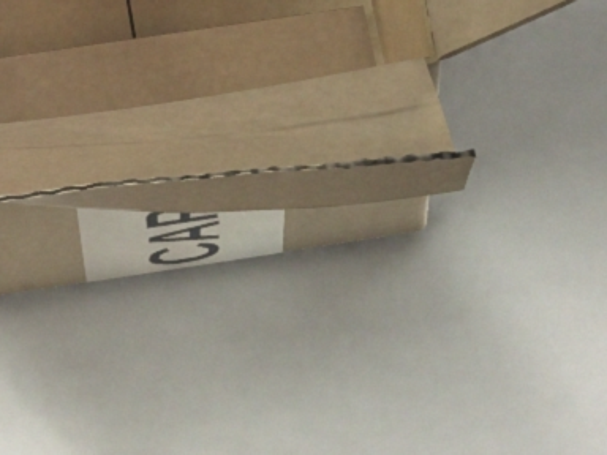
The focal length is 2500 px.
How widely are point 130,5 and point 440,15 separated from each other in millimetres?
142

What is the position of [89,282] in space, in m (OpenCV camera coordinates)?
(-0.059, 0.015, 0.688)

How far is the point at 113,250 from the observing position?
0.668 metres

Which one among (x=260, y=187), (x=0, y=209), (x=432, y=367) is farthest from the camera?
(x=432, y=367)

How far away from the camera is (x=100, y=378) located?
67.7 centimetres

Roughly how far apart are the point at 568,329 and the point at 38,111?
0.525 feet

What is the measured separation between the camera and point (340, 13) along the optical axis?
0.718m

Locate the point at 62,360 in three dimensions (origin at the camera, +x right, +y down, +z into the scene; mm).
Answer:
(-65, 36, 678)

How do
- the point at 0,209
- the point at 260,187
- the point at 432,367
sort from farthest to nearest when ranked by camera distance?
1. the point at 432,367
2. the point at 0,209
3. the point at 260,187

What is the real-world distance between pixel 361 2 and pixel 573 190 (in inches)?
3.26

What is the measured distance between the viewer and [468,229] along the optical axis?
2.288 feet

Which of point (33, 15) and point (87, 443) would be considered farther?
point (33, 15)

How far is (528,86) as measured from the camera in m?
0.716

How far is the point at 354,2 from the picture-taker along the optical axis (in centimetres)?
72.2

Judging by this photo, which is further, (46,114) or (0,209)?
(46,114)

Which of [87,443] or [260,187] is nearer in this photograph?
[260,187]

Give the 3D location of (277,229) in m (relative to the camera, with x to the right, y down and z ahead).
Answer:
(-0.007, 0.001, 0.675)

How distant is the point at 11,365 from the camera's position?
67.7 cm

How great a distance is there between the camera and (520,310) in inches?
27.09

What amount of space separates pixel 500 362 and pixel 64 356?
11.9 cm

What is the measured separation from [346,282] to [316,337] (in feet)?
0.061

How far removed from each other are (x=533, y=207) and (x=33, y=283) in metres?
0.141

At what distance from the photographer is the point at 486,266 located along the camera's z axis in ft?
2.274
